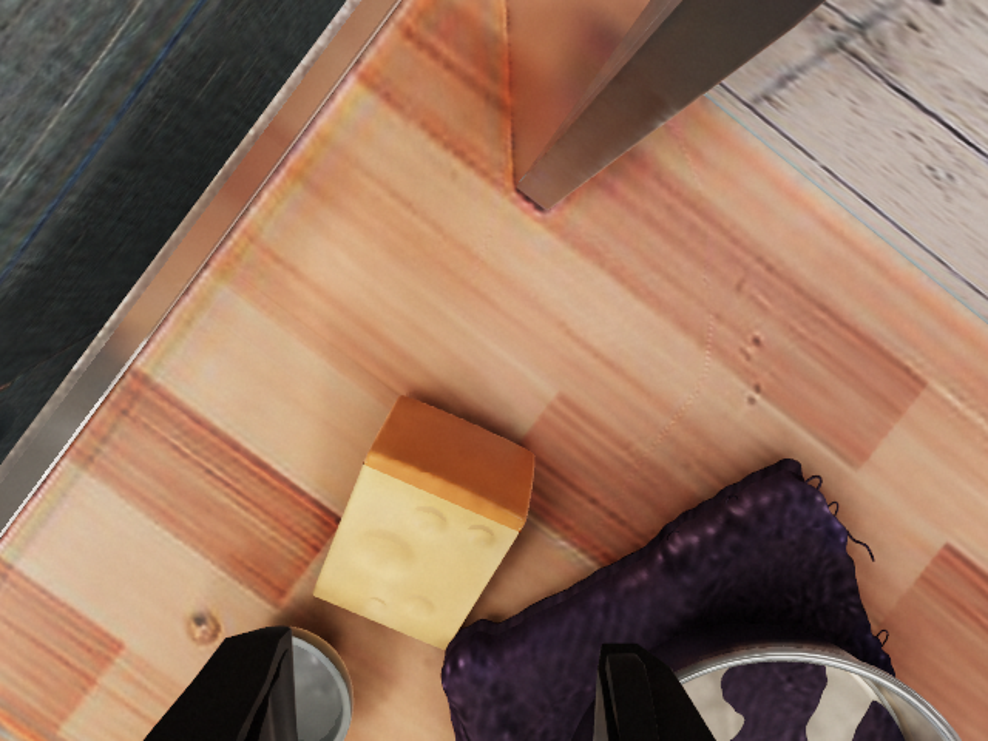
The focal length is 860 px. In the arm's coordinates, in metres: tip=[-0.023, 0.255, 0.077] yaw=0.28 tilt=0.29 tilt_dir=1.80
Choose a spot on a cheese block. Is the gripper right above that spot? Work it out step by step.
Cheese block: pixel (416, 558)
Spot straight below the gripper: (454, 579)
Gap right in the image ~ -0.009 m
Gap up in the image ~ 0.006 m
Image right, in the arm's axes = (cos(yaw), sin(yaw)) = (cos(0.28), sin(0.28)) = (0.961, 0.276)
Image up, in the arm's axes = (-sin(yaw), cos(yaw)) = (-0.276, 0.961)
Move = gap right * image right + gap up * image up = -0.009 * (0.961, 0.276) + 0.006 * (-0.276, 0.961) = (-0.010, 0.003) m
Goal = tip + move = (-0.023, 0.255) + (-0.010, 0.003) = (-0.033, 0.258) m
Length of the move = sqrt((-0.010)**2 + 0.003**2) = 0.010 m
Lined up (within 0.02 m)? 0.010 < 0.02, so yes
